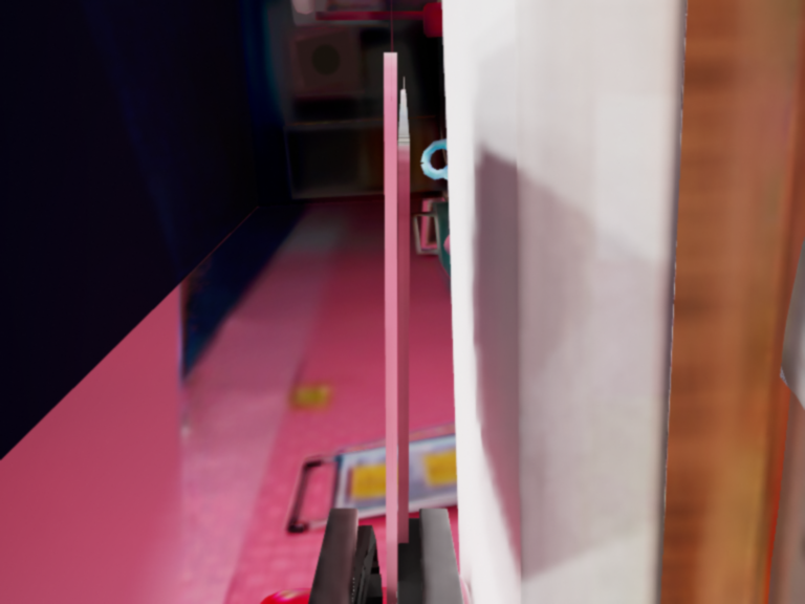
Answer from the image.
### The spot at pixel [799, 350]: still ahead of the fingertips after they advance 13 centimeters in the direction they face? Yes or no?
No.

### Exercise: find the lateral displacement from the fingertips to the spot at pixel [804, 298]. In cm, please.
Right by 10.5 centimeters.

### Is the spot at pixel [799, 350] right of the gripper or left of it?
Right.

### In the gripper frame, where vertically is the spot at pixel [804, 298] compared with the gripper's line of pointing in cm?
Up by 0.6 centimeters.

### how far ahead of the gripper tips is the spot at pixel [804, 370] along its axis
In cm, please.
9.0 centimeters.

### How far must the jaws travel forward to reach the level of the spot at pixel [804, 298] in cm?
9.6 centimeters.

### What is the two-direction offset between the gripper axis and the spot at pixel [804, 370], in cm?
Right by 10.5 centimeters; down by 1.1 centimeters.

